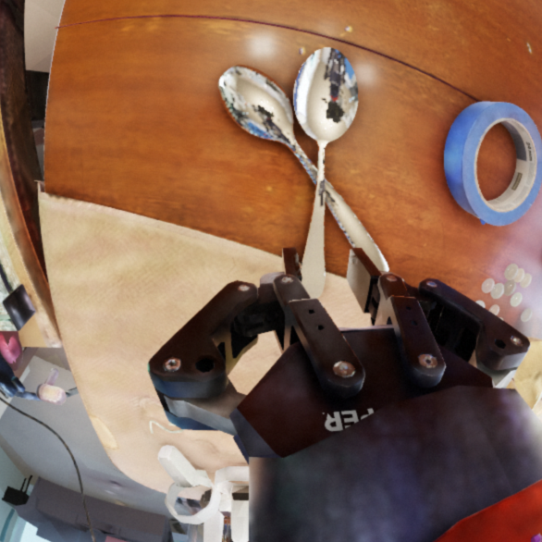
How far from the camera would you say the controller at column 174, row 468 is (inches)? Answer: 14
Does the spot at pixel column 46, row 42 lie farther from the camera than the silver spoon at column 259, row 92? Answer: yep
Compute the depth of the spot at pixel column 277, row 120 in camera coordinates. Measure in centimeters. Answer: 18
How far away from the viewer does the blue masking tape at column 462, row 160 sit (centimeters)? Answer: 18
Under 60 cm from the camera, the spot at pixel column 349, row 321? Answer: yep
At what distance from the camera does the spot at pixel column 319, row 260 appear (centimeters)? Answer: 23
